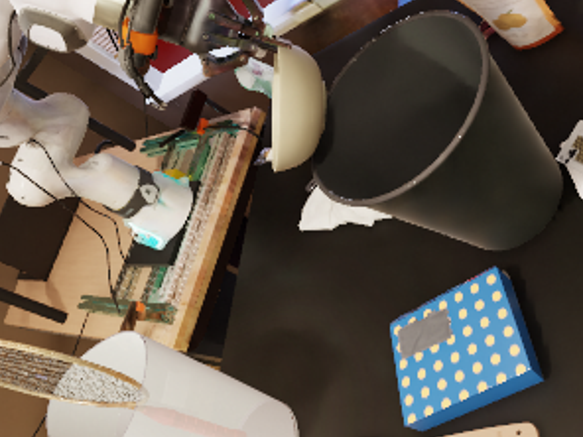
Pixel x=345, y=128 appears at a camera distance of 103 cm.
The distance of the beige bowl at pixel x=302, y=126 from the black bin at pixel x=388, y=146 is about 25 cm.
Along the camera's viewing axis, the beige bowl at pixel x=302, y=126 is 85 cm out.
Of pixel x=127, y=290 and the black bin at pixel x=388, y=146, the lower depth value goes to the black bin at pixel x=388, y=146.
Measured from the camera, the blue box at pixel x=497, y=359 is 92 cm away.
